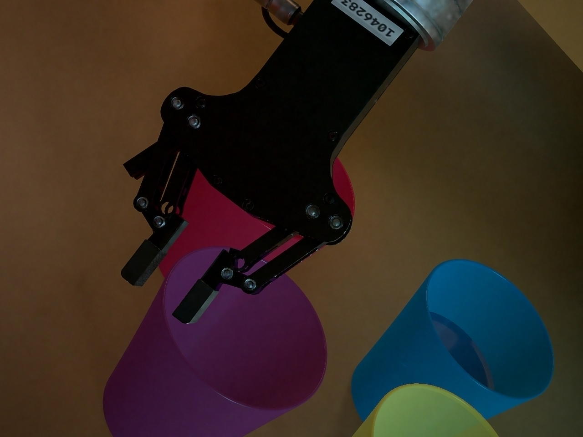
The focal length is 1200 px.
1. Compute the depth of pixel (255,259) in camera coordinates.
48.3 centimetres.
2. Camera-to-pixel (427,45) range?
49.2 centimetres.
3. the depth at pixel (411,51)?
49.4 centimetres.
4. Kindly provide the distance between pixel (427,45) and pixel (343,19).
3.7 centimetres.
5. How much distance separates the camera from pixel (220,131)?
48.3 centimetres.
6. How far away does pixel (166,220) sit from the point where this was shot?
48.8 centimetres.
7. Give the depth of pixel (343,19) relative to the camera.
48.3 centimetres.
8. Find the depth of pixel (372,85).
48.0 centimetres.
